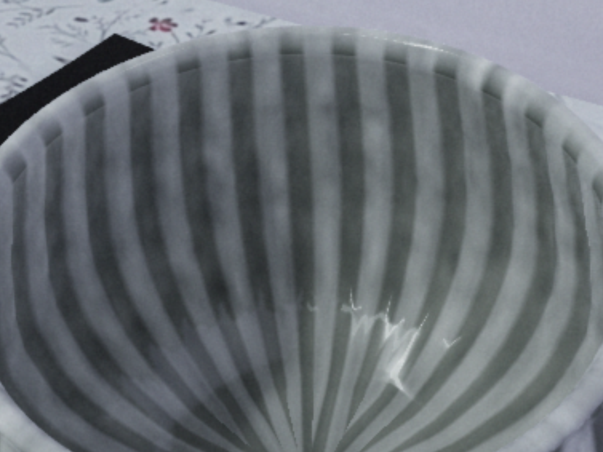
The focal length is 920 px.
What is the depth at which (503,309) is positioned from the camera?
0.554 feet

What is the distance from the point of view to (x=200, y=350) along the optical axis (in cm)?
18.1

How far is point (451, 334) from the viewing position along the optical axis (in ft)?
0.580

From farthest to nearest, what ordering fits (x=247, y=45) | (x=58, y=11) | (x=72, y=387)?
(x=58, y=11), (x=72, y=387), (x=247, y=45)

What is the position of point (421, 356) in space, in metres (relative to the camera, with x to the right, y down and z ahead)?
(0.023, 0.025, 0.179)

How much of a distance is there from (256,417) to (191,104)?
0.062 metres

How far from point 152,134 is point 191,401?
5.5 centimetres

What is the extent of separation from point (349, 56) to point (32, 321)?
0.226 feet

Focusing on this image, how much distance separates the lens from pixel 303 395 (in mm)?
179

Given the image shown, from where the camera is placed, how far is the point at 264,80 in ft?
0.493

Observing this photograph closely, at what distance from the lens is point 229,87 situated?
0.150 metres

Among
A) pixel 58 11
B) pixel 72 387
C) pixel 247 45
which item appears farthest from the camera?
pixel 58 11

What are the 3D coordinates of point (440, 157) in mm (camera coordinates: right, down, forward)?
(24, -12, 158)

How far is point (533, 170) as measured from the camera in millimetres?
141

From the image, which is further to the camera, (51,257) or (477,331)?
(477,331)

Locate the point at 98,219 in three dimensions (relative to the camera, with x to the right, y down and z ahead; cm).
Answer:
(-3.5, -0.1, 16.0)

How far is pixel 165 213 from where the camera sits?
17.0cm

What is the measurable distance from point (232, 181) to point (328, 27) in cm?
4.0

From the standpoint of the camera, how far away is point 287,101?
15.7 cm

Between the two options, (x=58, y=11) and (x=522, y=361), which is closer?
(x=522, y=361)

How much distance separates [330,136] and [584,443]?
0.082 meters
